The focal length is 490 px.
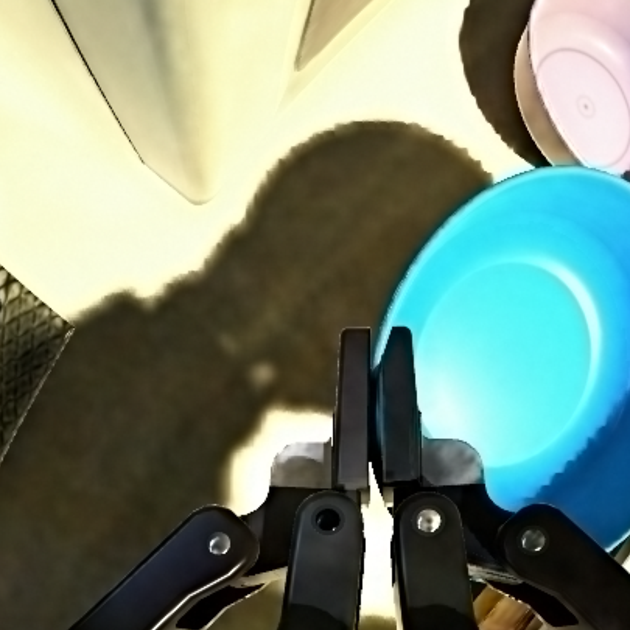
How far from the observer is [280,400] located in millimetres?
188

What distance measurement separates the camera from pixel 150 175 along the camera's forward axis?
0.178m

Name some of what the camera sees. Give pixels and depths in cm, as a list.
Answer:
- pink bowl (595, 105): 20.3 cm

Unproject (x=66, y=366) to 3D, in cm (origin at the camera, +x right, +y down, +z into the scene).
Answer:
(-9.6, 2.3, 17.5)

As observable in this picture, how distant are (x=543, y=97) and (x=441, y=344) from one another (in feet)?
0.336

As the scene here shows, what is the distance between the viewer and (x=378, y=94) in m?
0.191

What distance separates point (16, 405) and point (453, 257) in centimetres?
17.1

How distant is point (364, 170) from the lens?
0.191 m

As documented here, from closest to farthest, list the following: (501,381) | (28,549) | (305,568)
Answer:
(305,568) → (501,381) → (28,549)

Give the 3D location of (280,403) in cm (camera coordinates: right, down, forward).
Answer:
(-1.3, 3.4, 18.8)

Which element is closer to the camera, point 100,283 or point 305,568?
point 305,568

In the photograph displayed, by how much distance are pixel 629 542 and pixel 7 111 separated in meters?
0.548

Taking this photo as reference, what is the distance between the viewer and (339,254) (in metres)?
0.190

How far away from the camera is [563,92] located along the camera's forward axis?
0.200m

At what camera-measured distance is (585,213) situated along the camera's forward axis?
13.1 cm

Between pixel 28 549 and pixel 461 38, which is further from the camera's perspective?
pixel 461 38

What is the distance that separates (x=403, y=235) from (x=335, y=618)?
0.151 m

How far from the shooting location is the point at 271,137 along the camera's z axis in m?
0.185
